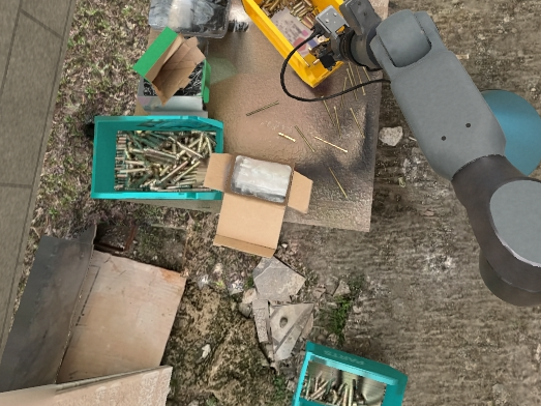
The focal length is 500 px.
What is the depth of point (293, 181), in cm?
96.3
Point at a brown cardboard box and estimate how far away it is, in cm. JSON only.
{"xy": [237, 218], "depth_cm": 97.3}
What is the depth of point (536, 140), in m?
1.124
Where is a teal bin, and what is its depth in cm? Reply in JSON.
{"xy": [104, 168], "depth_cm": 98.9}
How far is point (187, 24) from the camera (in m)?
1.025
